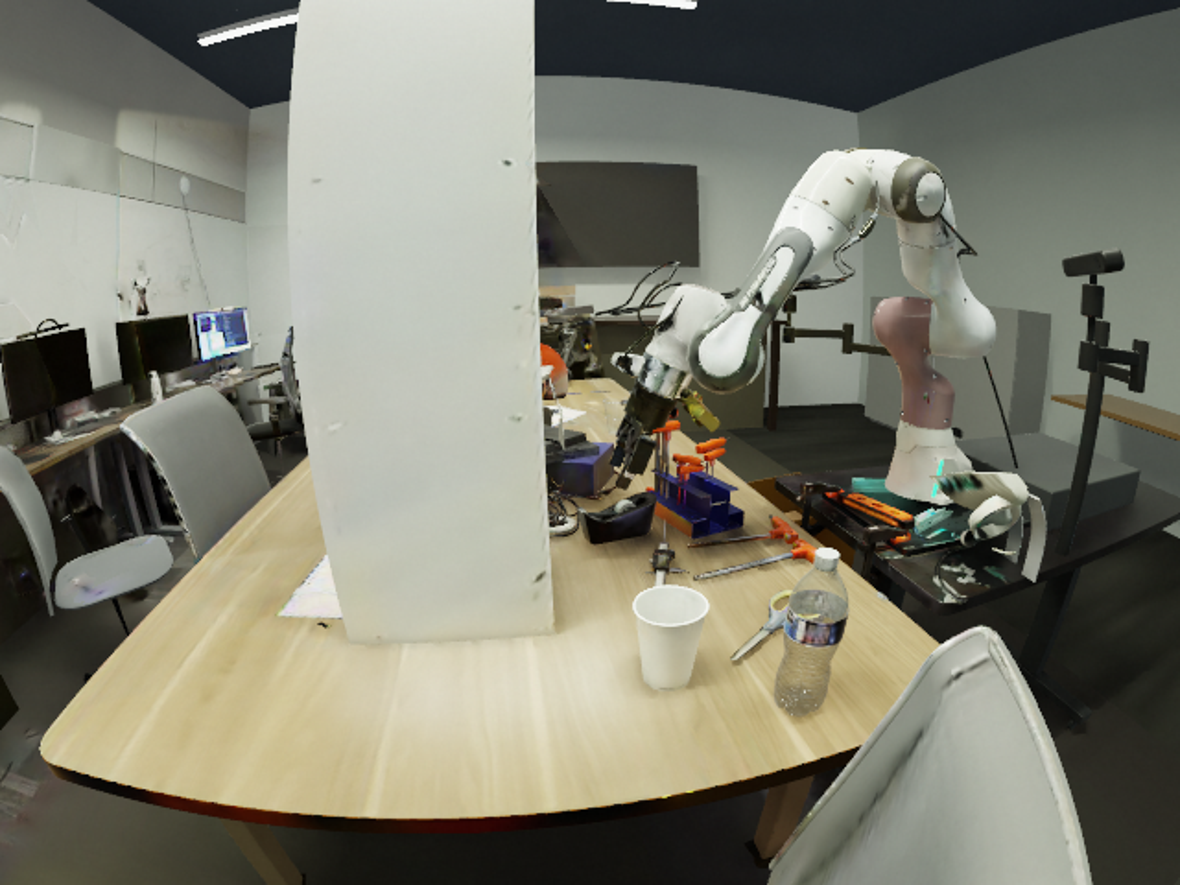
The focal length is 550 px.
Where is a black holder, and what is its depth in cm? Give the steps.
Pixel: (607, 531)
Edge pixels: (583, 528), (654, 511)
Apparent size = √((654 - 583)² + (528 - 511)²) = 73 px
Physical size ≈ 14.0 cm
Distance = focal length × physical size / apparent size = 550 × 14.0 / 73 = 105.5 cm
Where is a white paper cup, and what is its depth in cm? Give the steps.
Pixel: (670, 620)
Edge pixels: (637, 638), (700, 638)
Apparent size = 700 - 637 = 63 px
Physical size ≈ 7.1 cm
Distance = focal length × physical size / apparent size = 550 × 7.1 / 63 = 62.0 cm
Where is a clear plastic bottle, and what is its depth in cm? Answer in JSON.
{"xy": [808, 638], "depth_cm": 50.4}
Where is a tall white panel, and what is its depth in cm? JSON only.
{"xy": [469, 563], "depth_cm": 67.8}
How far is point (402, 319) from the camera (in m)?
0.59
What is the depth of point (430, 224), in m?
0.56
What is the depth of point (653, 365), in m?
0.83
